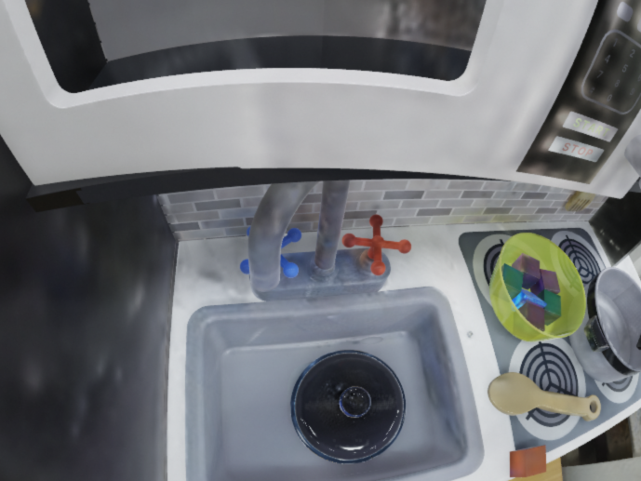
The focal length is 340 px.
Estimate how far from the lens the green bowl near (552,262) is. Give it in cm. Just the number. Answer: 33.0
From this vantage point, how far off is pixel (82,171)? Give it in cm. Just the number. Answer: 10.1
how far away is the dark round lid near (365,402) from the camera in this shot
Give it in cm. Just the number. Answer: 29.6
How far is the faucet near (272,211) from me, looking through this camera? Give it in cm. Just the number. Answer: 16.0
